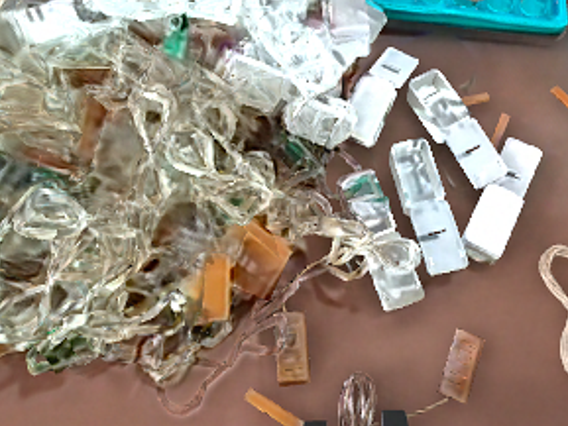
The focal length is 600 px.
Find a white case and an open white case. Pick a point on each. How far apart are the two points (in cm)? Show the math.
White case: at (380, 87), depth: about 23.8 cm
Open white case: at (484, 169), depth: about 23.4 cm
Difference across the image: about 5.2 cm
Depth difference = 23.8 - 23.4 = 0.4 cm
Distance = sqrt(difference across the image^2 + depth difference^2) = sqrt(5.2^2 + 0.4^2) = 5.2 cm
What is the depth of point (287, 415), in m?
0.201
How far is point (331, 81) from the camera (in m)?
0.224
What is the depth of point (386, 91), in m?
0.237
